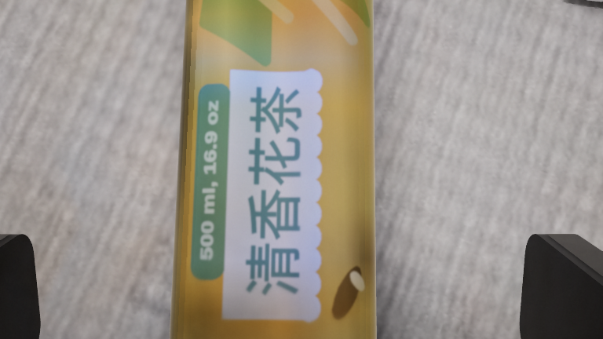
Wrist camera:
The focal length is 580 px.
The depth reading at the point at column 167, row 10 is 22.8 centimetres.
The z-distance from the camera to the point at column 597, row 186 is 21.9 centimetres.
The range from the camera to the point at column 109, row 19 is 22.7 centimetres.
